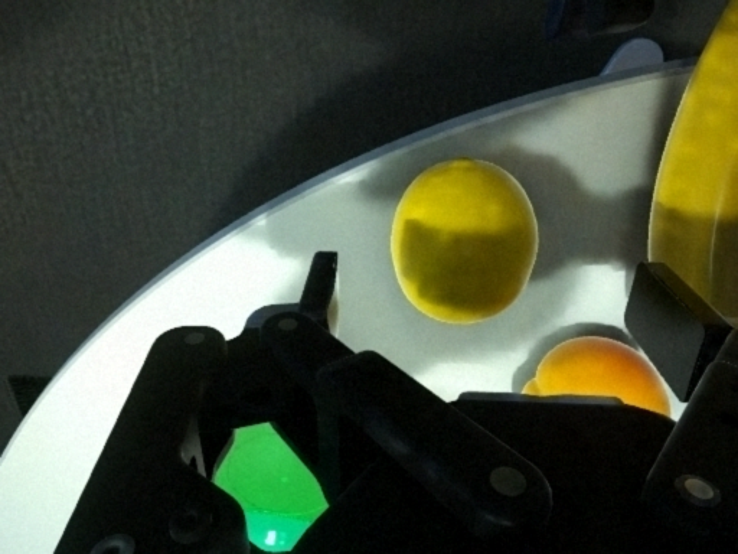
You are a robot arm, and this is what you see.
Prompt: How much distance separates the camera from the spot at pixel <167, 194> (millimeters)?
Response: About 1005 millimeters.

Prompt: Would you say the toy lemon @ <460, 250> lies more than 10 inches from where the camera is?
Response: nope

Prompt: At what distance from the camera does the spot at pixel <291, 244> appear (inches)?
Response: Looks like 9.1 inches.

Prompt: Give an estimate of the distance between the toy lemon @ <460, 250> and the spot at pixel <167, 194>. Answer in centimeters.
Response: Looks like 93.8 centimeters.

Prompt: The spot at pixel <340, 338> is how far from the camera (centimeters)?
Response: About 25.4 centimeters.

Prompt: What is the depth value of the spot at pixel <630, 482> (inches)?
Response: The depth is 3.1 inches.

